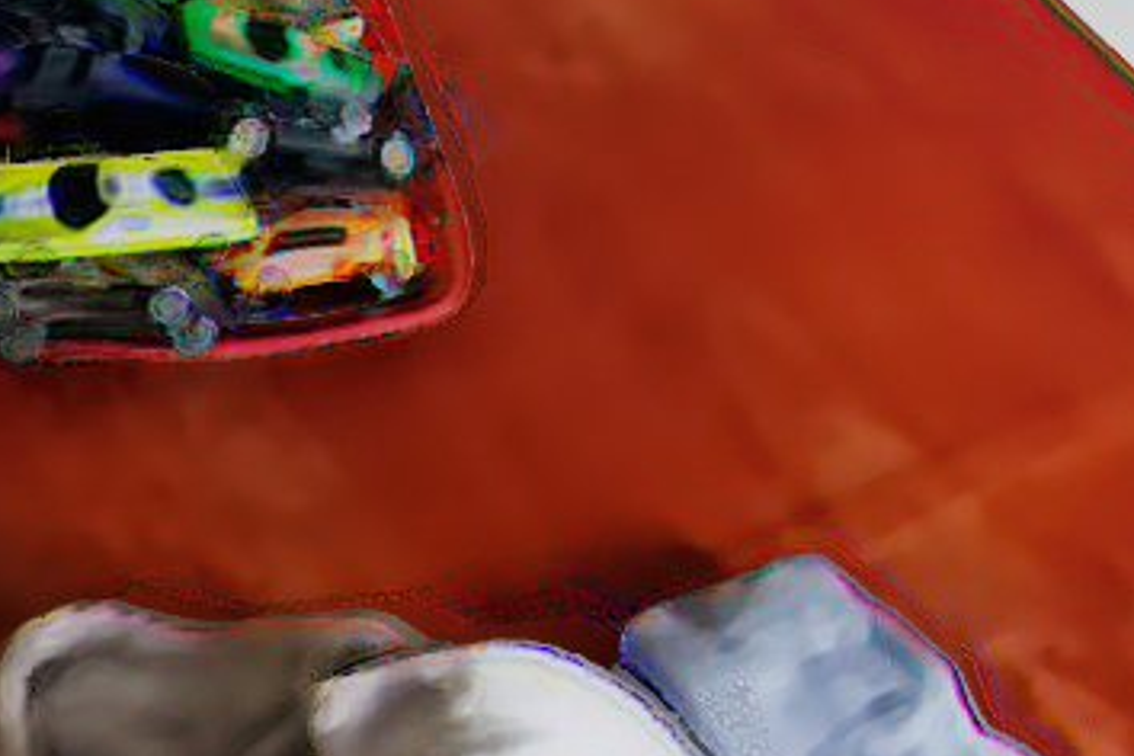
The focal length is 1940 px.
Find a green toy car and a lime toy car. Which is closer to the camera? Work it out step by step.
Green toy car: at (353, 97), depth ≈ 51.3 cm
Lime toy car: at (187, 206), depth ≈ 45.8 cm
Depths: 45.8 < 51.3
Answer: lime toy car
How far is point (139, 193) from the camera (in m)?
0.452
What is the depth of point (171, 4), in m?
0.552
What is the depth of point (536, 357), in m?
0.544
